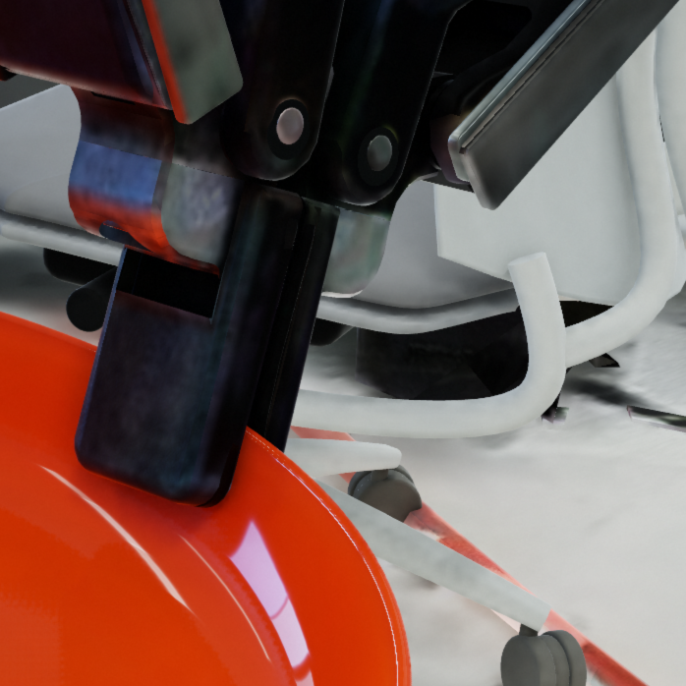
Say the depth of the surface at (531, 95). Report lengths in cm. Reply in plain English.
I'd say 31.0 centimeters.
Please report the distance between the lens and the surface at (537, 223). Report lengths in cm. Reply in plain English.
I'd say 183.2 centimeters.
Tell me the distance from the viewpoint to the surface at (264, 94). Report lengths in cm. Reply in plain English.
It's about 28.3 centimeters away.
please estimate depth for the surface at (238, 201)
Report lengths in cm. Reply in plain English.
It's roughly 29.0 centimeters from the lens.
